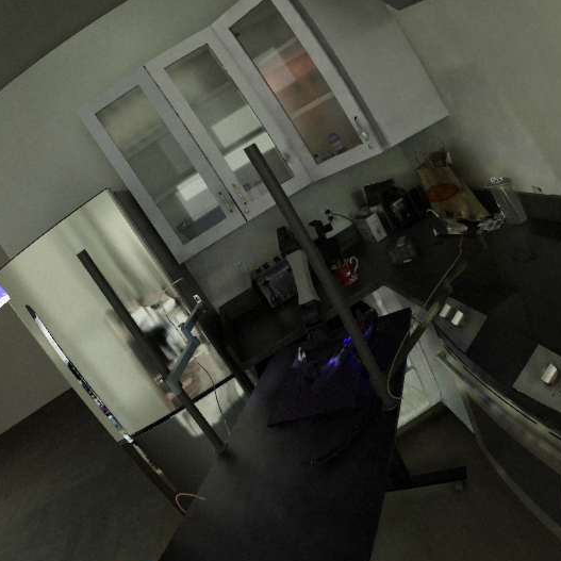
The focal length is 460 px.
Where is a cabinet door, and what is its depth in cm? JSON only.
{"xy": [165, 198], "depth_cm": 202.7}
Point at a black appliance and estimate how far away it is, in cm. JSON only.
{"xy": [408, 217], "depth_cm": 215.2}
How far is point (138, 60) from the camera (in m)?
2.099
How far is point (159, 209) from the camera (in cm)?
203.7
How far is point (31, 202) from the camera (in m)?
2.319
